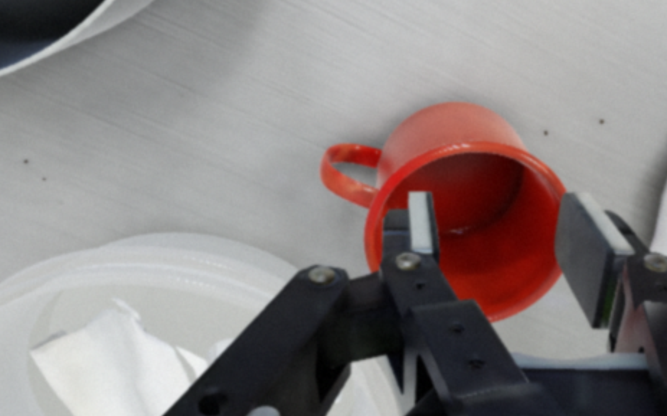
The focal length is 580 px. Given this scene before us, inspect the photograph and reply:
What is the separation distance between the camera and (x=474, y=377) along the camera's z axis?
84mm

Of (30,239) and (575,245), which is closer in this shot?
(575,245)

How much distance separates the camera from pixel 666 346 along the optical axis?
8.9 cm

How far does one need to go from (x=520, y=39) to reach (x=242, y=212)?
0.177 m

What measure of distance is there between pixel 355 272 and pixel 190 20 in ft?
0.540

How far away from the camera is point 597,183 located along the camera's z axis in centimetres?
31.3

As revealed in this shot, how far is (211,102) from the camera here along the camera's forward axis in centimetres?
31.2

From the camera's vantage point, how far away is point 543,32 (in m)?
0.282

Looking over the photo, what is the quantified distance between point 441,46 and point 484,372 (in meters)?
0.231

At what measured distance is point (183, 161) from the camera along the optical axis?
32.8 centimetres

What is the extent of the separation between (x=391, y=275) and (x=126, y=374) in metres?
0.276

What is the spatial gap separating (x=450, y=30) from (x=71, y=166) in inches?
8.56

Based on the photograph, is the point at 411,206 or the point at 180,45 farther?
the point at 180,45

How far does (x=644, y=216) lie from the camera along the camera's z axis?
32.0cm

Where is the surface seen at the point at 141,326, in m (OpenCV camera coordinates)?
(-0.099, 0.062, 0.307)

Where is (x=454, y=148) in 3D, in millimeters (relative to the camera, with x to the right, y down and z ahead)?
(48, -23, 226)

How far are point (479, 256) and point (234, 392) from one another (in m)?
0.232

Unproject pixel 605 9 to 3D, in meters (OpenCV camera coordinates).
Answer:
(0.131, -0.096, 0.275)

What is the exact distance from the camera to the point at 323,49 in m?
0.295

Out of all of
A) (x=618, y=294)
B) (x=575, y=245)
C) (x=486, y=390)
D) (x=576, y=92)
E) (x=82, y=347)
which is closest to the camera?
(x=486, y=390)

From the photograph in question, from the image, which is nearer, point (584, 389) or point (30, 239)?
point (584, 389)

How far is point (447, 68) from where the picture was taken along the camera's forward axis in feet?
0.962

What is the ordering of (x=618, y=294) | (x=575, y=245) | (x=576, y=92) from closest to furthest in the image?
1. (x=618, y=294)
2. (x=575, y=245)
3. (x=576, y=92)
